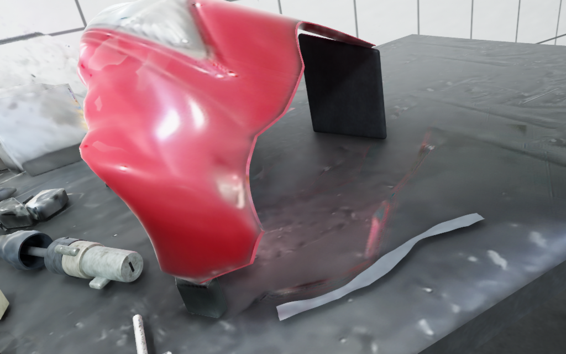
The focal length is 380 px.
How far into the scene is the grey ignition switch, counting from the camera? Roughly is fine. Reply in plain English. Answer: 34 cm, roughly.
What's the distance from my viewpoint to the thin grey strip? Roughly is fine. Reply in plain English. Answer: 29 cm or so.
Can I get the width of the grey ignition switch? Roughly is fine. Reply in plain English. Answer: Roughly 3 cm.
